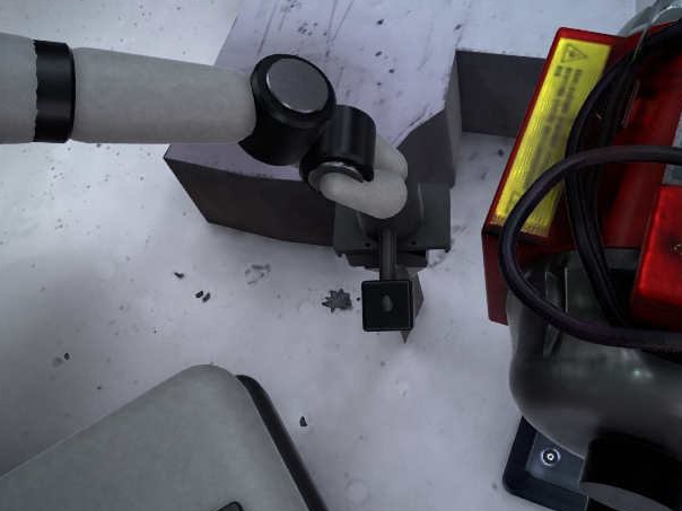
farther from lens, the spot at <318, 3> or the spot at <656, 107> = the spot at <318, 3>
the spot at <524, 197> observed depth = 0.303 m
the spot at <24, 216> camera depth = 1.029 m
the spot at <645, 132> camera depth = 0.332 m
